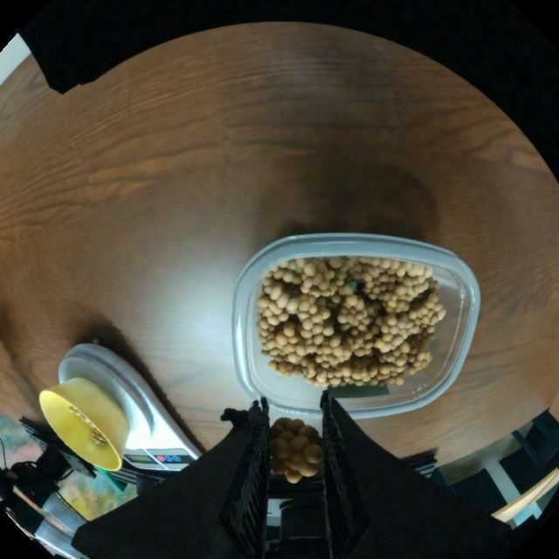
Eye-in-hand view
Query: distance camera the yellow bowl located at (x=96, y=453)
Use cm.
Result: 19.2 cm.
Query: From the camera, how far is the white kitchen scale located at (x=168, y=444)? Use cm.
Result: 23.6 cm.
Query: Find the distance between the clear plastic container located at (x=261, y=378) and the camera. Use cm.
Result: 15.6 cm.
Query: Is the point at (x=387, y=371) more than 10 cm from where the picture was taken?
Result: Yep.
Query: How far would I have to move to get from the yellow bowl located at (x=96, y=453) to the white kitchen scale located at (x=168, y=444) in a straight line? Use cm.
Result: 10.1 cm.
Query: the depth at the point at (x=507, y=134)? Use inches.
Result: 6.2 in.
